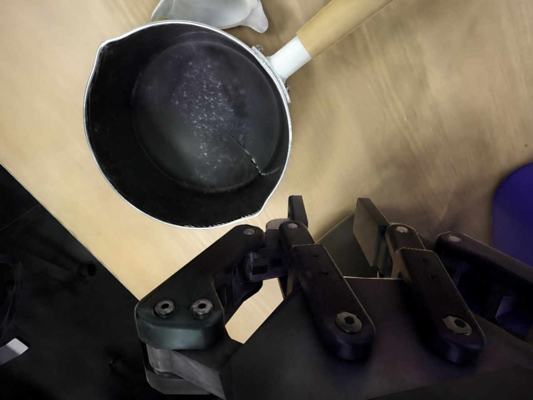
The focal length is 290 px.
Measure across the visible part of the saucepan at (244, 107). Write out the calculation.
True span ≈ 14.0 cm
Opposite edges: (236, 37), (257, 215)
Span in pixels = √((257 - 236)² + (215 - 37)²) = 179 px
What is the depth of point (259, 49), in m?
0.212
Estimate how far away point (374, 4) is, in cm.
18.7
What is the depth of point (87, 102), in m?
0.220
